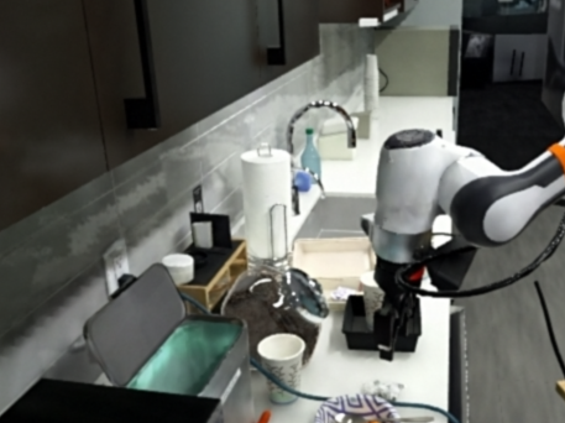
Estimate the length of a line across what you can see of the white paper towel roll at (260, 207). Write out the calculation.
Real span ≈ 13.0 cm
Edge pixels: (243, 208), (291, 206)
Span in the image = sqrt((291 - 243)^2 + (208 - 206)^2) = 48 px
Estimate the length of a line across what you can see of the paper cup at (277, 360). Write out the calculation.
Real span ≈ 7.5 cm
Edge pixels: (261, 359), (301, 363)
Span in the image = sqrt((301 - 261)^2 + (363 - 359)^2) = 40 px
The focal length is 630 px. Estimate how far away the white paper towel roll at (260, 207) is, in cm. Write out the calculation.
Distance from the camera = focal length * real span / span in the image = 630 * 13.0 / 48 = 170.6 cm
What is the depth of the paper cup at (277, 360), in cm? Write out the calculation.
Distance from the camera = focal length * real span / span in the image = 630 * 7.5 / 40 = 118.1 cm
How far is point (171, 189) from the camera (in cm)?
138.3
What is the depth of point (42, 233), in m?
0.946
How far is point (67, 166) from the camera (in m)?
0.467
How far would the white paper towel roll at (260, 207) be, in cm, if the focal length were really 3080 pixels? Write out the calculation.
Distance from the camera = focal length * real span / span in the image = 3080 * 13.0 / 48 = 834.2 cm
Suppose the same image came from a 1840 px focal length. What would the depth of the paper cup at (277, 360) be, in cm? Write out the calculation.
Distance from the camera = focal length * real span / span in the image = 1840 * 7.5 / 40 = 345.0 cm
